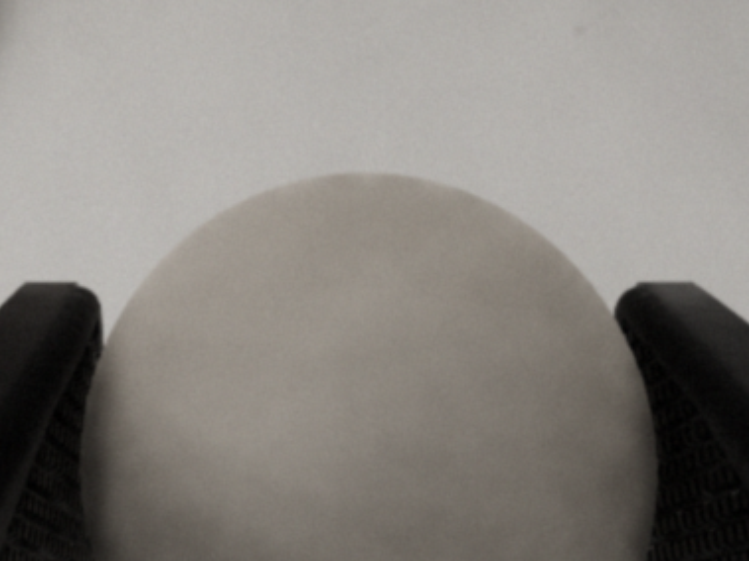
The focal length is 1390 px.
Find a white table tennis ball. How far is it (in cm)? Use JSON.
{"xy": [412, 358], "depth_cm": 8.2}
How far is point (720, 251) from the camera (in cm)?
23.4
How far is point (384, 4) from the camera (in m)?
0.230
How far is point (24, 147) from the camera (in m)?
0.232
